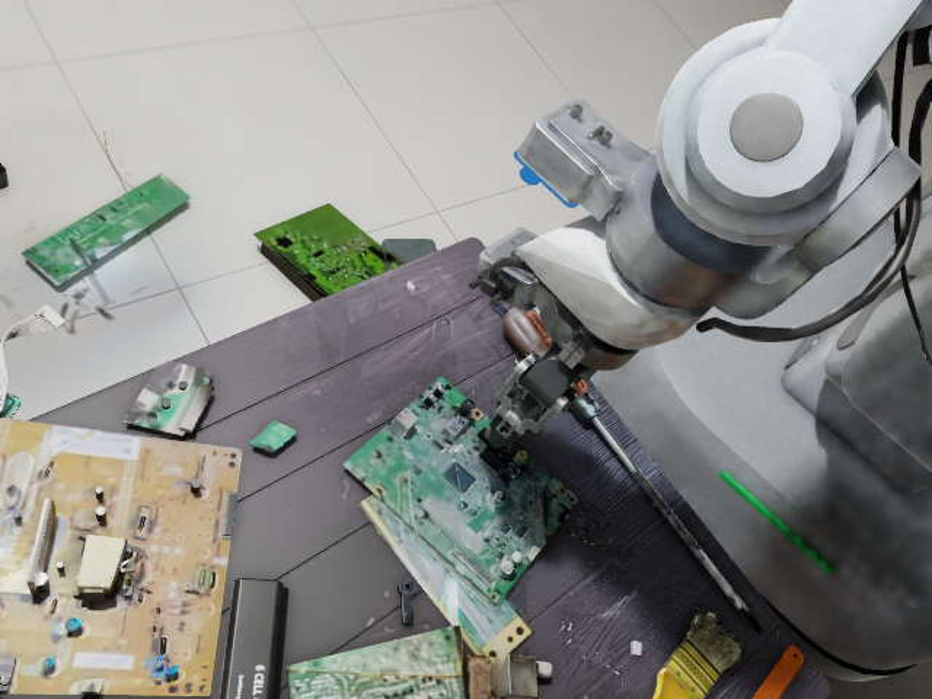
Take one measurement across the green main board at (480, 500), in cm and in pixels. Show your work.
Real span ≈ 14.9 cm
Opposite edges: (391, 419), (538, 553)
Span in pixels = √((538 - 391)² + (553 - 419)²) = 199 px
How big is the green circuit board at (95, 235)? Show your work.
Real span ≈ 21.6 cm
Opposite edges: (39, 269), (177, 186)
Span in pixels = √((177 - 39)² + (269 - 186)²) = 161 px
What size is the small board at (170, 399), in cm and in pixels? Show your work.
Real span ≈ 5.5 cm
Opposite edges: (155, 430), (189, 365)
Span in pixels = √((189 - 155)² + (430 - 365)²) = 73 px
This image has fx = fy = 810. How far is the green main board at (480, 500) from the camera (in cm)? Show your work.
Depth = focal length · real span / span in pixels = 810 · 14.9 / 199 = 60.6 cm
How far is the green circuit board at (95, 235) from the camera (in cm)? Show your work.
Depth = focal length · real span / span in pixels = 810 · 21.6 / 161 = 108.7 cm
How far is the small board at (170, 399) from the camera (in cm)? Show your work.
Depth = focal length · real span / span in pixels = 810 · 5.5 / 73 = 61.0 cm
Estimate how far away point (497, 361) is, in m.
0.695
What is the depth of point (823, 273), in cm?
107.8
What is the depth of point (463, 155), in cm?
136.3
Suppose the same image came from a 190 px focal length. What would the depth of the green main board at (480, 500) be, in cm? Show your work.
Depth = focal length · real span / span in pixels = 190 · 14.9 / 199 = 14.2 cm
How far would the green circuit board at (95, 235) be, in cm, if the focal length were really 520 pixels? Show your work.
Depth = focal length · real span / span in pixels = 520 · 21.6 / 161 = 69.8 cm
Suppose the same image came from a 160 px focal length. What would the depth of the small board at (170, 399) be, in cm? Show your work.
Depth = focal length · real span / span in pixels = 160 · 5.5 / 73 = 12.1 cm
